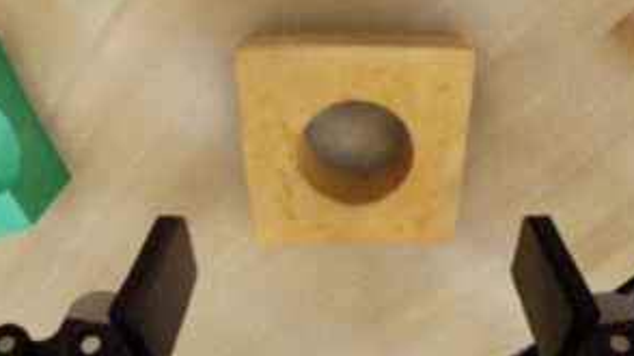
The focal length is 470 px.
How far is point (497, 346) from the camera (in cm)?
23.9
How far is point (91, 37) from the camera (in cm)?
15.6
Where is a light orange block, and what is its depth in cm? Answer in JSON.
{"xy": [266, 100], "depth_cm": 14.6}
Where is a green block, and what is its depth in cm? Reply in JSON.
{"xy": [5, 178], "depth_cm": 15.4}
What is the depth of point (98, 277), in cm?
21.5
